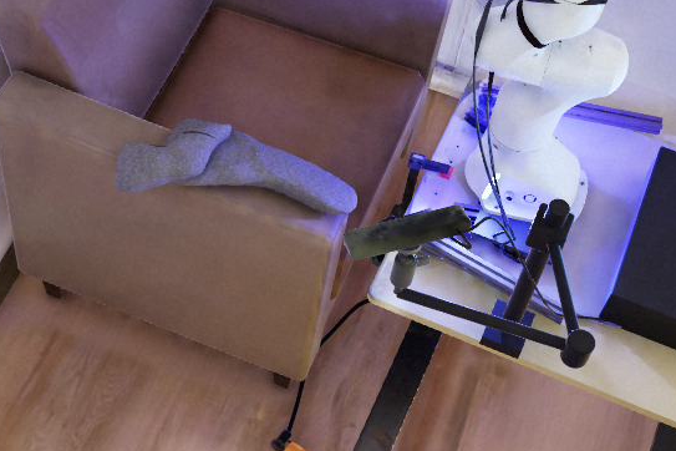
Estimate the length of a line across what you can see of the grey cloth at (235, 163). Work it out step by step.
Real size ≈ 38.1 cm
Endpoints: (120, 151), (330, 173)
Size in the image = √((330 - 120)² + (173 - 151)²) = 211 px
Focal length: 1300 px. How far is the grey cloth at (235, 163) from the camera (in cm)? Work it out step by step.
Distance = focal length · real size / size in the image = 1300 · 38.1 / 211 = 234.7 cm
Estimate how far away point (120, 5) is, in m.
2.539
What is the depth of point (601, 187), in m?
2.415
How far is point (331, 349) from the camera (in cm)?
304.6
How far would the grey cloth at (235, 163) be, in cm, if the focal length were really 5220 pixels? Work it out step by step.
Distance = focal length · real size / size in the image = 5220 · 38.1 / 211 = 942.6 cm
